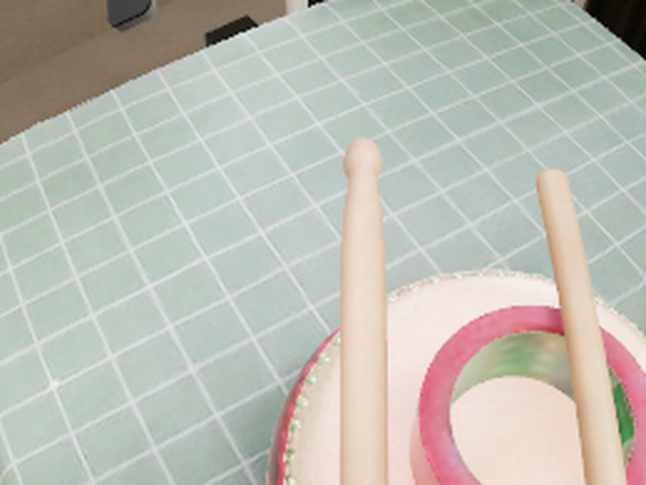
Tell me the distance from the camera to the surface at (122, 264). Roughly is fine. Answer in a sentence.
It's about 20 inches away.
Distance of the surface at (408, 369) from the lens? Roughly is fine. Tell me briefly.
Roughly 12 inches from the viewpoint.
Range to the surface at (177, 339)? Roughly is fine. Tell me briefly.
Approximately 18 inches.
